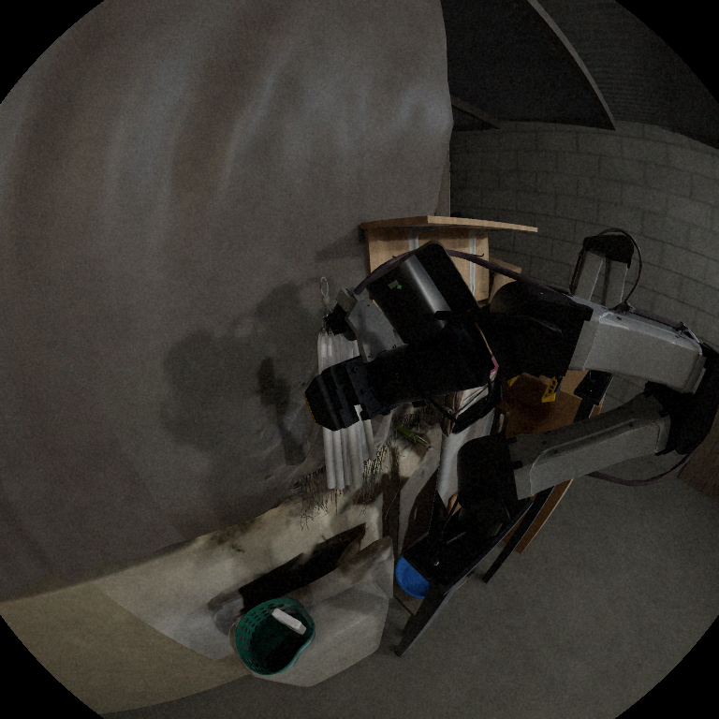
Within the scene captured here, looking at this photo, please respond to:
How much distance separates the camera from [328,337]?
0.345m

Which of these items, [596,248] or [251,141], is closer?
[251,141]

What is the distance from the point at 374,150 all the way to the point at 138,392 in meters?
0.492

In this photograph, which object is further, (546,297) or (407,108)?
(407,108)

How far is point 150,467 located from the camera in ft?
1.109

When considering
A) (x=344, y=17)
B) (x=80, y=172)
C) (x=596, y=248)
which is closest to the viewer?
(x=80, y=172)

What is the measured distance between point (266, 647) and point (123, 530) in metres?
0.469

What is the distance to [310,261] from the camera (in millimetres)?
433

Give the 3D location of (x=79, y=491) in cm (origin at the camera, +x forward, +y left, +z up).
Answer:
(27.4, 40.3, -18.9)

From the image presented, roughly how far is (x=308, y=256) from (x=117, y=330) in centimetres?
28.2

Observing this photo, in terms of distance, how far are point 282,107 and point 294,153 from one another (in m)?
0.069

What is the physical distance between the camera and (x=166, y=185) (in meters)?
0.259

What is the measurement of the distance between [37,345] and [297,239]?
1.220 feet

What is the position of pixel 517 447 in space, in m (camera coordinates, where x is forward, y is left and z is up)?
(0.293, -0.173, -0.097)

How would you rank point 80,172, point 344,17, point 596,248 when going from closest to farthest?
point 80,172 < point 344,17 < point 596,248

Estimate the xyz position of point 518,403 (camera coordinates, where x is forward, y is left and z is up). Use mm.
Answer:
(1190, -690, -189)

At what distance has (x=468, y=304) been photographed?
0.211m

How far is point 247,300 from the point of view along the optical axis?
0.378 meters

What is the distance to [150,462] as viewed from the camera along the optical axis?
33.6 cm

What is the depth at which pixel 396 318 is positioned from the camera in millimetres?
231

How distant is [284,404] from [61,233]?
0.406m

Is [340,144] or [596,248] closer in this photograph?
[340,144]

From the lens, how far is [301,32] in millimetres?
230
